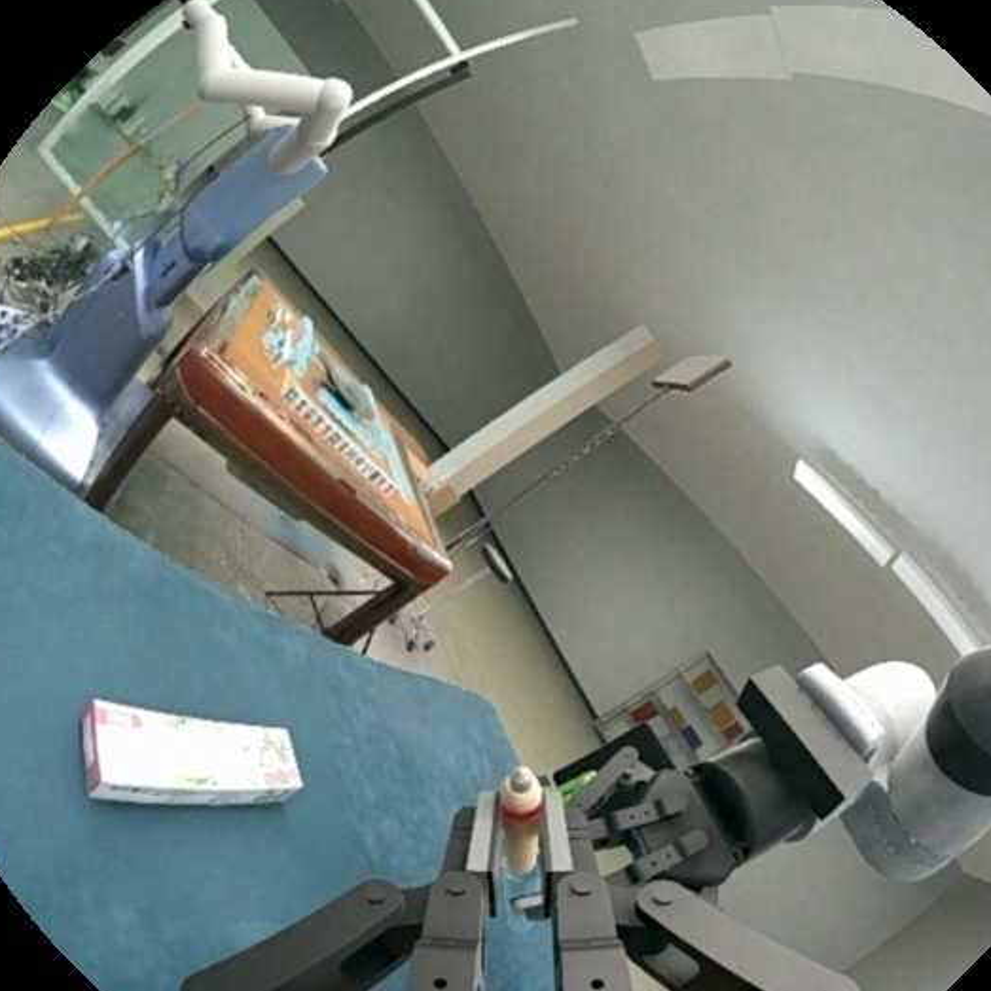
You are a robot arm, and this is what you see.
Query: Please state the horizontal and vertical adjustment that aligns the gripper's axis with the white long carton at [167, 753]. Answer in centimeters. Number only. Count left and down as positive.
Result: (25.0, 7.5)
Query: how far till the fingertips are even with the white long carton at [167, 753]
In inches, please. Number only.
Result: 3.5
